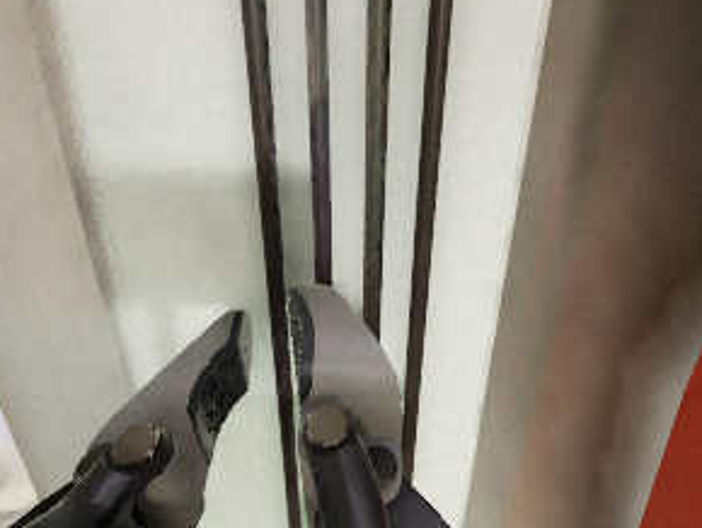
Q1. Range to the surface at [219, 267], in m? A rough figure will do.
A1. Estimated at 0.12 m.

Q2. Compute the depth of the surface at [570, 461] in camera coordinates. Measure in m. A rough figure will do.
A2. It's 0.09 m away.

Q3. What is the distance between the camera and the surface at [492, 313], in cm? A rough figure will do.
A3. Depth: 13 cm.

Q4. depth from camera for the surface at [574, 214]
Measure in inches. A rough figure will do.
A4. About 3 in from the camera.

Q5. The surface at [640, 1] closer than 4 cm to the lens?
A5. No.

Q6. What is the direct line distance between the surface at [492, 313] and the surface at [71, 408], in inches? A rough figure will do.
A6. 5 in or so.

